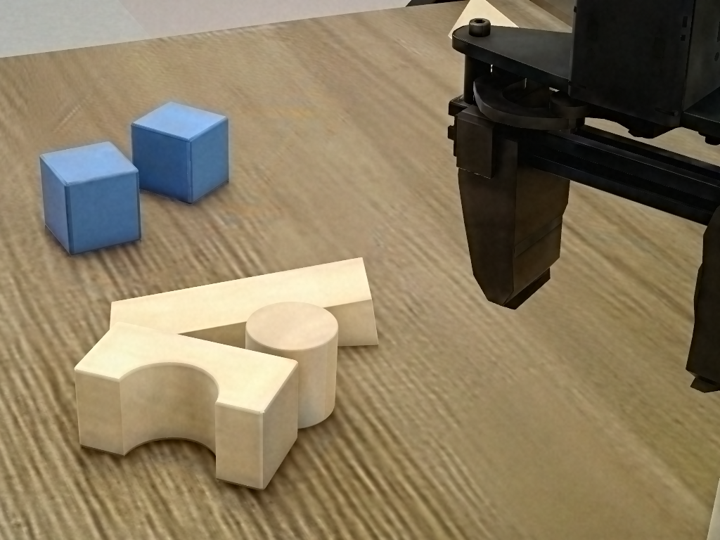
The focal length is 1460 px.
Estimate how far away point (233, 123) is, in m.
0.659
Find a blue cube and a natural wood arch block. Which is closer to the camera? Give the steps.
Blue cube: at (166, 148), depth ≈ 58.1 cm
Natural wood arch block: at (252, 407), depth ≈ 41.7 cm
Depths: 41.7 < 58.1
Closer: natural wood arch block
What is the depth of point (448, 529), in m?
0.419
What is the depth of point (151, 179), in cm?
59.2
